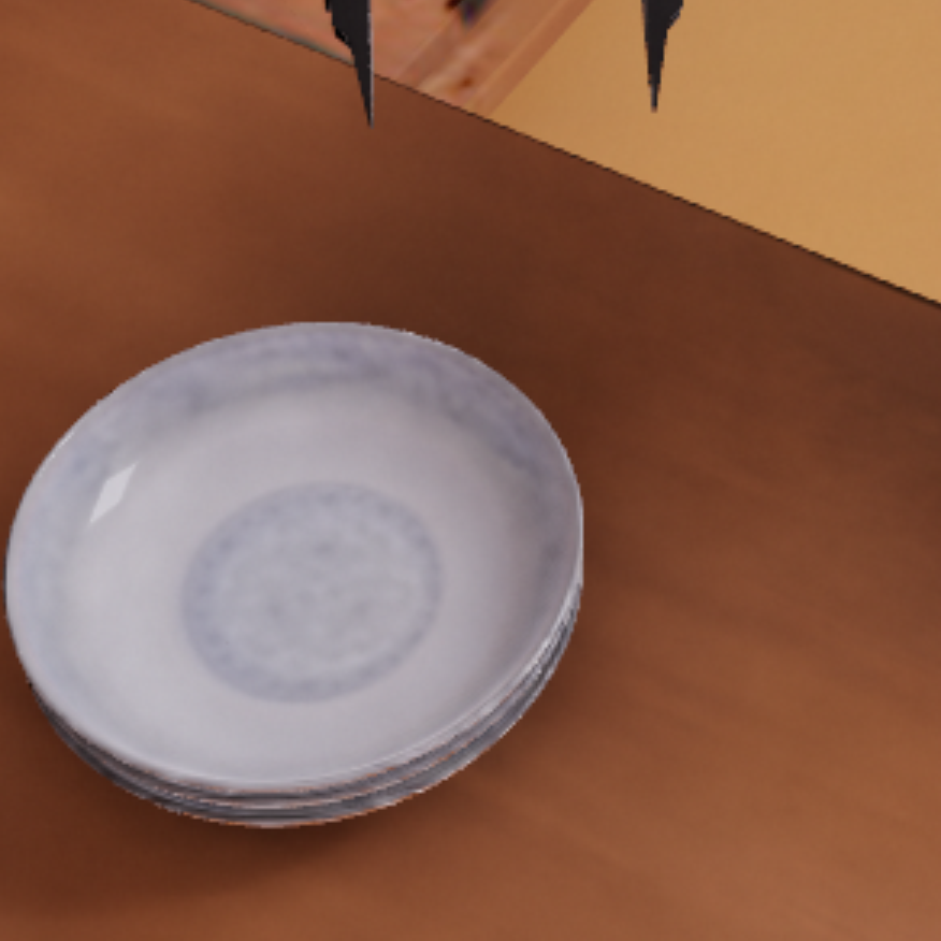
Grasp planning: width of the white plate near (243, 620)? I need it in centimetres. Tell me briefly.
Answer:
Somewhere near 20.5 cm.
